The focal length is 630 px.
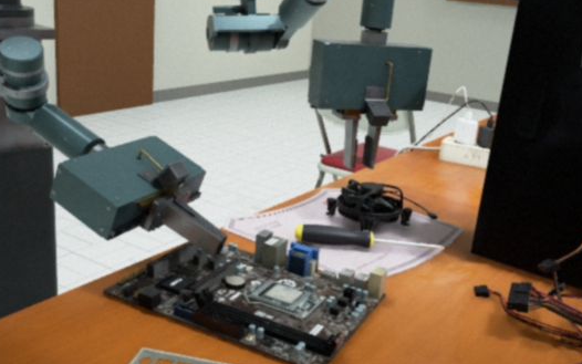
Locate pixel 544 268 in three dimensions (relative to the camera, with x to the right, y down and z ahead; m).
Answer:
(0.250, 0.085, 0.618)

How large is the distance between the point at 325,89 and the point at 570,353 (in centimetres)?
40.4

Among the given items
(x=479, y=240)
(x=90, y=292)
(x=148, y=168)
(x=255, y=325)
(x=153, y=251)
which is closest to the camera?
(x=255, y=325)

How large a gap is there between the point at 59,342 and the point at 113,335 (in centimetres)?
4.6

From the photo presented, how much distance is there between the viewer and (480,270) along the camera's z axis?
76.8 cm

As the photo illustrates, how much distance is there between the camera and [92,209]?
62.6 centimetres

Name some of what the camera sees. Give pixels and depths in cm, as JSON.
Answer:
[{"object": "multicolour power supply cables", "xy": [521, 295], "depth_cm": 61.6}, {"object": "black motherboard", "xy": [293, 277], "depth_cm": 69.7}, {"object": "black handled screwdriver", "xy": [339, 237], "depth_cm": 78.0}, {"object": "white phone charger", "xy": [467, 132], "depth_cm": 121.9}, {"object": "black cpu cooler", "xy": [367, 199], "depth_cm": 84.5}]

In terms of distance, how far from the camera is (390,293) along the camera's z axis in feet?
2.26

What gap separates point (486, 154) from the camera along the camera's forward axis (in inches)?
47.57

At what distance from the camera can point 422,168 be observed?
118.2cm

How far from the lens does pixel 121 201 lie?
618mm

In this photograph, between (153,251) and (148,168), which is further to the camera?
(153,251)

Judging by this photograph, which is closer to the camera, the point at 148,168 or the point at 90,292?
the point at 90,292

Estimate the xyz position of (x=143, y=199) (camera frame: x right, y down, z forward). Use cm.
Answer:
(-15.1, 1.8, 64.4)

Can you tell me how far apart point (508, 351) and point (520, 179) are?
0.751 feet

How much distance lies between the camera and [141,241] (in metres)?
2.56

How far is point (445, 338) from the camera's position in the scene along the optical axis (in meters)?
0.61

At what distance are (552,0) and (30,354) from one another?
0.63 metres
